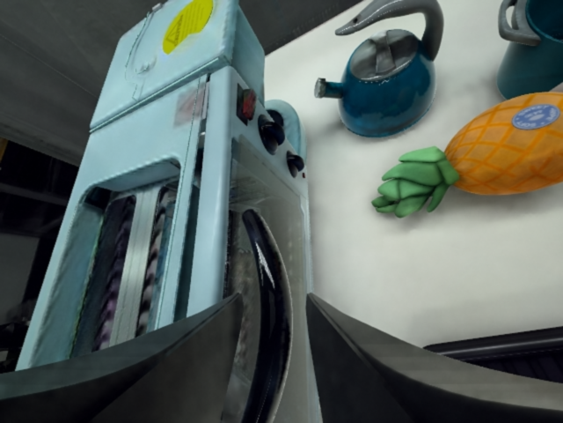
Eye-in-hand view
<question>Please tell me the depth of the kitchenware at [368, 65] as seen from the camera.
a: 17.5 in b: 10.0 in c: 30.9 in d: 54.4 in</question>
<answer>b</answer>
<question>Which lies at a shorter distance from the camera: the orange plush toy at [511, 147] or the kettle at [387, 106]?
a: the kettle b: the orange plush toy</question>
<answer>b</answer>
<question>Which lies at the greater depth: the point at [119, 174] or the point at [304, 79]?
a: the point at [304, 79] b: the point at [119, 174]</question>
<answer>a</answer>
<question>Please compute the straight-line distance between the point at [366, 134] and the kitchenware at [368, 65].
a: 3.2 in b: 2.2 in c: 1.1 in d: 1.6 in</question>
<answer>a</answer>
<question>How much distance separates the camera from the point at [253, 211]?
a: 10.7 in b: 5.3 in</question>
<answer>b</answer>
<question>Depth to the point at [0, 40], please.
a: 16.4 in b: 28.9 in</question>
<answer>b</answer>
